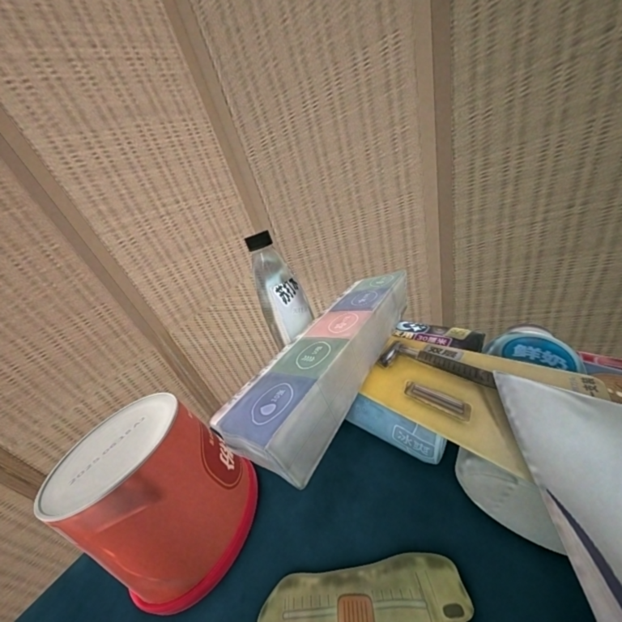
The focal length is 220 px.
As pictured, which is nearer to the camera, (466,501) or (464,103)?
(466,501)

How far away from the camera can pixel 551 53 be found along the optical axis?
523 millimetres

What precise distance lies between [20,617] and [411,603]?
322 mm

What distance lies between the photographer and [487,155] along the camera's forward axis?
2.126ft

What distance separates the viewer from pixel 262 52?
63.6 cm

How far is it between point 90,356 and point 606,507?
100.4 centimetres

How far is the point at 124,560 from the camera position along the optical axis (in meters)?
0.13

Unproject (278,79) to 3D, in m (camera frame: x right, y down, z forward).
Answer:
(-0.101, -0.709, 0.660)

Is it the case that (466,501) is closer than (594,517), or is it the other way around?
(594,517)

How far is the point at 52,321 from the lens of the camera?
0.61 m

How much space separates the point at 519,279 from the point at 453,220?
0.33m

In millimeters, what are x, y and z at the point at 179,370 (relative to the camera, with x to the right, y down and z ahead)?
(-509, 230, 833)

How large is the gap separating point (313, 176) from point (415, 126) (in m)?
0.34

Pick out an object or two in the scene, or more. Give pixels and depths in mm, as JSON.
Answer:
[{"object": "clear bottle", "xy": [291, 318], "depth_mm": 264}, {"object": "red canister", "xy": [155, 509], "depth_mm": 136}, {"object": "colourful tissue multipack", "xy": [327, 356], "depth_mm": 175}]

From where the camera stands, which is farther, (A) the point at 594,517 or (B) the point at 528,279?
(B) the point at 528,279

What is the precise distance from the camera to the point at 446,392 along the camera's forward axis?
16.9 centimetres

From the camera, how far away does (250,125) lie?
72.9cm

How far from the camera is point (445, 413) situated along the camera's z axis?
155 millimetres
